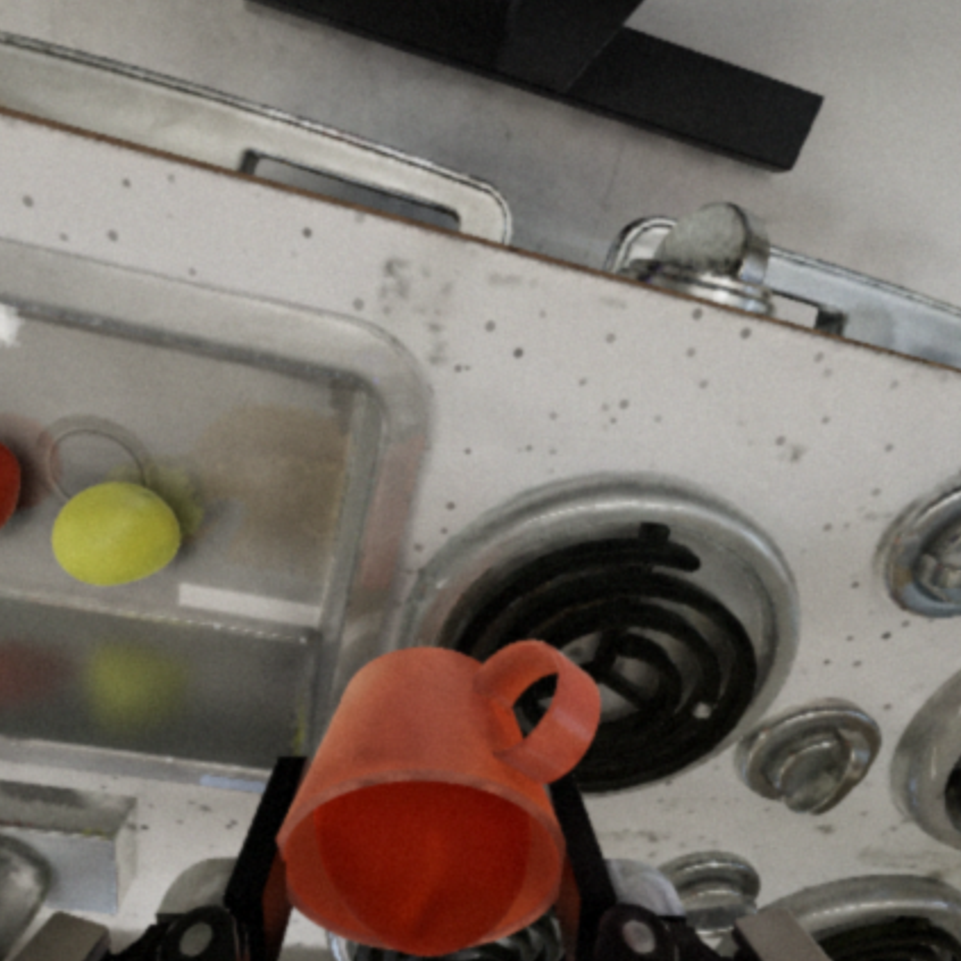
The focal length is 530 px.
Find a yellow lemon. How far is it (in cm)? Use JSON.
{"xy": [117, 516], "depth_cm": 19.7}
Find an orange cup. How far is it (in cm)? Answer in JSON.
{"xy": [437, 707], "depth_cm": 11.0}
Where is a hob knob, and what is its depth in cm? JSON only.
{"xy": [839, 764], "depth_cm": 19.2}
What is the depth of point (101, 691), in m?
0.219
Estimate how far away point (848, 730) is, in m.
0.195
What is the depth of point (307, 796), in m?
0.098
